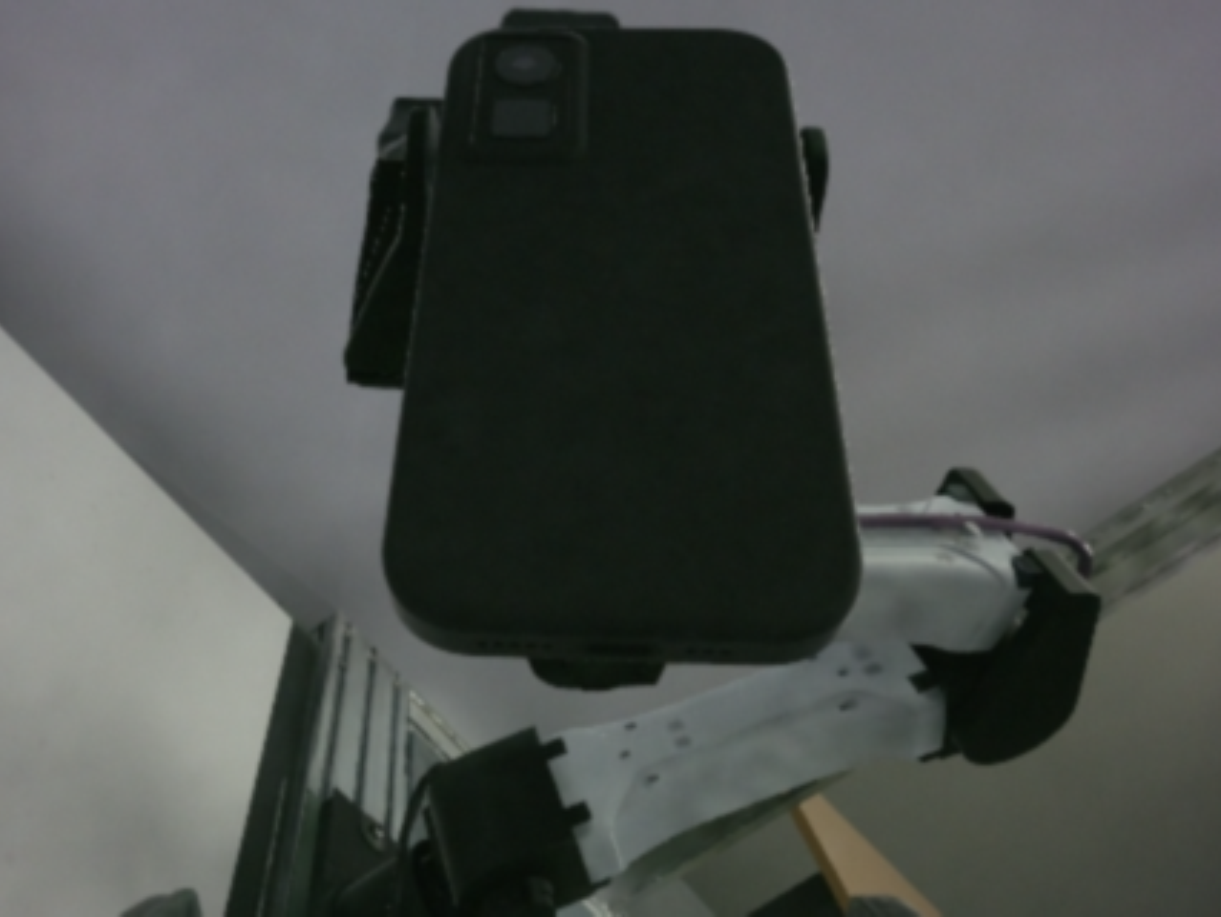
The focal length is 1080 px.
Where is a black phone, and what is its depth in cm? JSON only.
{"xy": [640, 362], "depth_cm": 18.9}
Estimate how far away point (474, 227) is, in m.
0.208
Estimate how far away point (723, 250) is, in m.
0.204
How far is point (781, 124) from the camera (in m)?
0.224
